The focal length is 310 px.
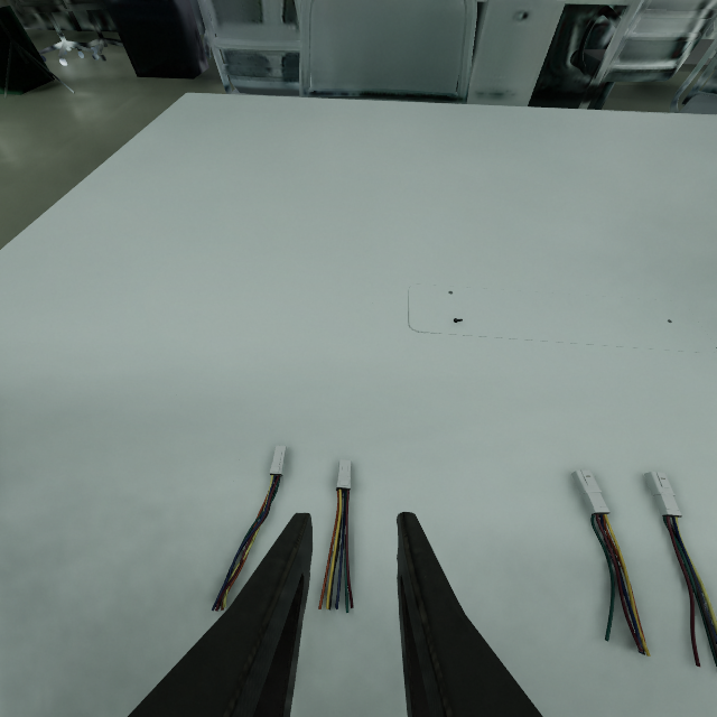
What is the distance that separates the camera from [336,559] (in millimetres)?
182

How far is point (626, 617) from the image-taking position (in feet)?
0.54

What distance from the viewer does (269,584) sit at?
0.07 m

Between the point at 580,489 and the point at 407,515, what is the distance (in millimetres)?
182

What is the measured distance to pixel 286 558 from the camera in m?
0.07

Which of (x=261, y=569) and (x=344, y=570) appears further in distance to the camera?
(x=344, y=570)

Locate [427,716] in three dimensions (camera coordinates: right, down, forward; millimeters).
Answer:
(15, 77, 66)

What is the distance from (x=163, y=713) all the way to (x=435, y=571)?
0.05 metres

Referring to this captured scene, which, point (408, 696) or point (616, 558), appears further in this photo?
point (616, 558)

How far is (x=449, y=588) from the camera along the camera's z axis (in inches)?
2.51

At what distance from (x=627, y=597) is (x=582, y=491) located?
56 millimetres

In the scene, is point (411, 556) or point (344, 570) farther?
point (344, 570)

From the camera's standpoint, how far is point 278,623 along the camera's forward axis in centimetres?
6.1

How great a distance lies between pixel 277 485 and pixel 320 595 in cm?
6.8

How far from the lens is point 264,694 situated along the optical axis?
0.07 metres

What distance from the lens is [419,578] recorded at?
6.7 centimetres

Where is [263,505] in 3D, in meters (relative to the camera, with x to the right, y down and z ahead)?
(-0.062, 0.097, 0.200)
